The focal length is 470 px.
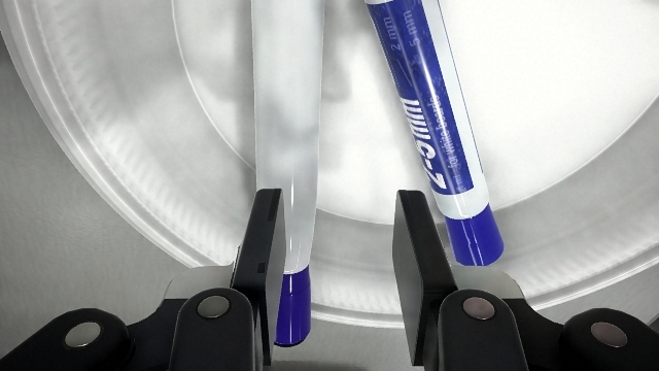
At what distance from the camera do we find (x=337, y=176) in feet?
0.57

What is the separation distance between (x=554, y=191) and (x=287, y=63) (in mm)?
115

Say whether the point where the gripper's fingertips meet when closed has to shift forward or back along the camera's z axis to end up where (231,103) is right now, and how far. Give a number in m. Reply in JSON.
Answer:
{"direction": "forward", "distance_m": 0.030}

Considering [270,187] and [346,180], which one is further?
[346,180]

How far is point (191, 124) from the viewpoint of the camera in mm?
152

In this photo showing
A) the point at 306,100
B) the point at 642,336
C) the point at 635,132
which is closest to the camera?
the point at 642,336

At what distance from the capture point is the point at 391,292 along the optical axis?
0.19 meters

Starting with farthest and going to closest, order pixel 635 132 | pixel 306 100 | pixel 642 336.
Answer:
pixel 635 132
pixel 306 100
pixel 642 336

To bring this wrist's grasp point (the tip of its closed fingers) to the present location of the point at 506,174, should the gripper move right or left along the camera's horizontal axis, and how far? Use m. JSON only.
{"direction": "right", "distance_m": 0.062}

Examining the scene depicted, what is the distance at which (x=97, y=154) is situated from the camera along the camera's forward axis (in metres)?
0.14

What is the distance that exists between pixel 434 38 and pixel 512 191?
0.08 m

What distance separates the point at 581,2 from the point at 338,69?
0.234 ft

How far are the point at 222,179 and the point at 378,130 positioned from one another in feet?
0.18

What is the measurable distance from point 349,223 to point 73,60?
0.357 ft

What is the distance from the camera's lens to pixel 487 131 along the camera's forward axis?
0.16 m

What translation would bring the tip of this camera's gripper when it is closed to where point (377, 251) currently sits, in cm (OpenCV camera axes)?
(1.6, 1.6, 6.4)

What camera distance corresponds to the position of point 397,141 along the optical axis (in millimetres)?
163

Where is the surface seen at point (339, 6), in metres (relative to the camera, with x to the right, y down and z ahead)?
(0.003, -0.051, 0.133)

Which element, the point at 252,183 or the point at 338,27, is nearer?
the point at 338,27

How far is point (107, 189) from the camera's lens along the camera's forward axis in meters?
0.14

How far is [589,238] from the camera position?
0.17m

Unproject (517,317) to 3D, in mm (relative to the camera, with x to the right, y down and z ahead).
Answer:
(33, 23, 81)

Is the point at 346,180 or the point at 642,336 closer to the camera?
the point at 642,336

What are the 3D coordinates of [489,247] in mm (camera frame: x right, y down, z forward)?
(56, 22, 164)

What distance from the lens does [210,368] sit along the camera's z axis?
6.6cm

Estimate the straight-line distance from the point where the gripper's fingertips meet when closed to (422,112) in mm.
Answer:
40
